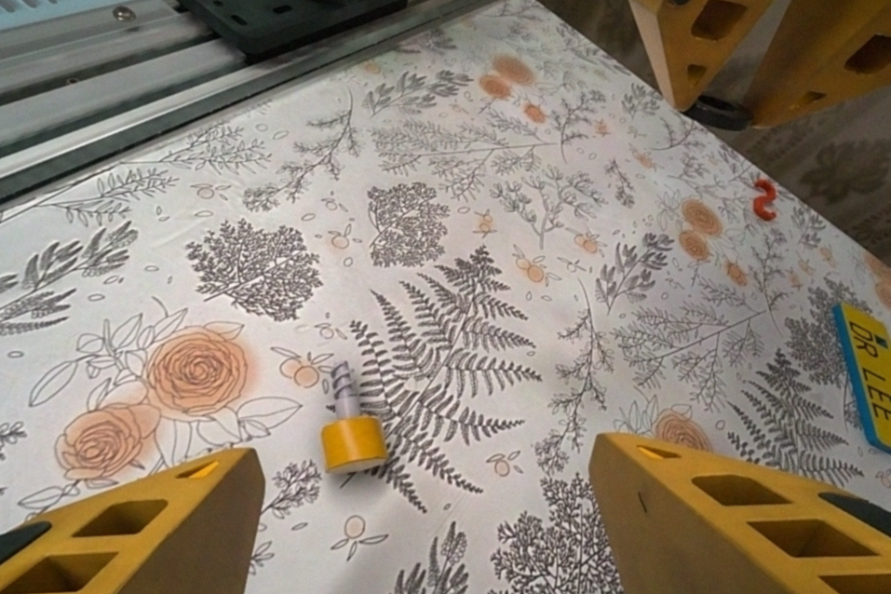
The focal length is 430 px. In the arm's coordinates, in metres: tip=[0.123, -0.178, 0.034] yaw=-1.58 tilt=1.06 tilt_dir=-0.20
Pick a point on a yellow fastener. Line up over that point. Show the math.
Yellow fastener: pixel (342, 447)
Going straight down, the gripper lands at: (352, 508)
Gap right in the image: about -0.008 m
Gap up in the image: about 0.020 m
Image right, in the arm's axes = (cos(yaw), sin(yaw)) = (cos(-1.58), sin(-1.58)) = (-0.009, -1.000)
Image up, in the arm's axes = (-sin(yaw), cos(yaw)) = (1.000, -0.009)
Move = gap right * image right + gap up * image up = -0.008 * (-0.009, -1.000) + 0.020 * (1.000, -0.009) = (0.020, 0.008) m
New position = tip + move = (0.123, -0.178) + (0.020, 0.008) = (0.143, -0.170) m
Distance to move = sqrt(0.020^2 + 0.008^2) = 0.022 m
Lined up already (within 0.02 m)? 0.022 >= 0.02, so no
